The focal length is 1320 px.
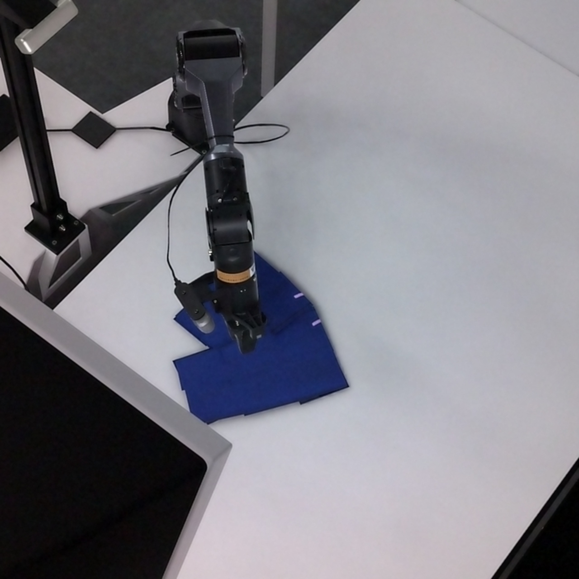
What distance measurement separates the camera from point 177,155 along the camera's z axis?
2.27 metres

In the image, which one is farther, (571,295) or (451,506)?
(571,295)

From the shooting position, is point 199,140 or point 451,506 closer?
point 451,506

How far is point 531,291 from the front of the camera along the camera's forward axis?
7.029ft

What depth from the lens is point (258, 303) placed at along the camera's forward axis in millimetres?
1885

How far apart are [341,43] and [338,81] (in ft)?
0.28

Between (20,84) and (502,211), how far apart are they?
842 millimetres

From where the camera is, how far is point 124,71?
3.24 meters

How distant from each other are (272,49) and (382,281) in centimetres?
105.8

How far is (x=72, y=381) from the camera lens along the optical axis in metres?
1.05

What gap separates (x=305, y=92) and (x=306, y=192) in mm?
205

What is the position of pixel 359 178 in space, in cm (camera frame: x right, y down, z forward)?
(11.9, -18.8, 223.3)

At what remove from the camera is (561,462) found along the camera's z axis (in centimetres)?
200.6

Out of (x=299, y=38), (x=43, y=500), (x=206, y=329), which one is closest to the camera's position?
(x=43, y=500)

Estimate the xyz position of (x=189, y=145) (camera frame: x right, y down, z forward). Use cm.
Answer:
(-17.3, -24.8, 227.2)

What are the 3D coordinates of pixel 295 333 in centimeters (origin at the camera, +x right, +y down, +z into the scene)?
(1.0, 7.0, 207.6)

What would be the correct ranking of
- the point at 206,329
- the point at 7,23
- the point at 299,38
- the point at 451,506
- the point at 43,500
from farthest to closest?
the point at 299,38, the point at 451,506, the point at 206,329, the point at 7,23, the point at 43,500

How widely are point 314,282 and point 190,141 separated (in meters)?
0.34

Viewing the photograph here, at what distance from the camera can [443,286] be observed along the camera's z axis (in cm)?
214.1

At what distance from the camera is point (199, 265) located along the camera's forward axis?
214.4 centimetres

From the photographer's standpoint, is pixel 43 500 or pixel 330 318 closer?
pixel 43 500

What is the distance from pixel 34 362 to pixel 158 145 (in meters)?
1.25

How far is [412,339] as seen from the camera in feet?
6.87
